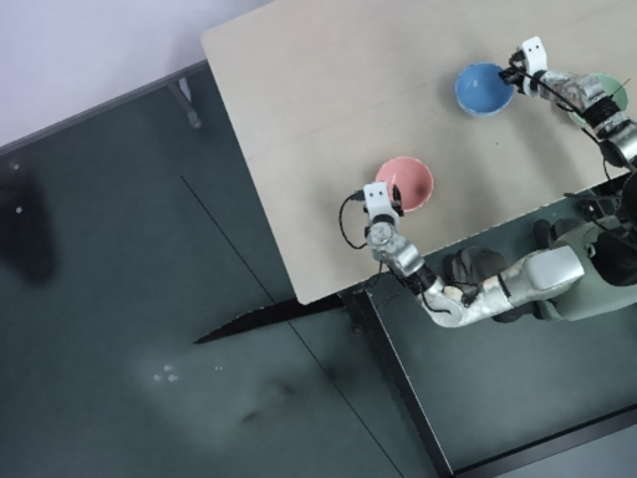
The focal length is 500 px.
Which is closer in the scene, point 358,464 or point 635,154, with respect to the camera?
point 635,154

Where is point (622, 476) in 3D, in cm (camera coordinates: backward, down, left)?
(-170.1, 81.4, -104.4)

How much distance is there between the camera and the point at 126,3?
1414 mm

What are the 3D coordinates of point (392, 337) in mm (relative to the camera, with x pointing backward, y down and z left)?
(-1884, 376, -282)

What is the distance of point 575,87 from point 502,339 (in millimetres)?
1103

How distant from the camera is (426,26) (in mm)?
1290

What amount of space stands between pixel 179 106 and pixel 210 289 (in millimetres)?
833

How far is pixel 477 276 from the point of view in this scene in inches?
52.11

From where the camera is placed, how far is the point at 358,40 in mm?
1304

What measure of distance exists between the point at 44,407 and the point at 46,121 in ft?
3.684

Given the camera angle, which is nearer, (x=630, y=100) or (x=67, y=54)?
(x=630, y=100)

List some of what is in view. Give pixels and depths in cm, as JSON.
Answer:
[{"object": "blue bowl", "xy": [474, 86], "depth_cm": 122.0}]

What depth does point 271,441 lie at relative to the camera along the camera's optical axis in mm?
1856

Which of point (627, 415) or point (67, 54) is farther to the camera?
point (627, 415)

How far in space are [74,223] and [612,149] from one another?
2.010m

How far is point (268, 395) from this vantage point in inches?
74.52

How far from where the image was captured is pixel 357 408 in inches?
72.65

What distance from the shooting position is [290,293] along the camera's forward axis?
1.965 m
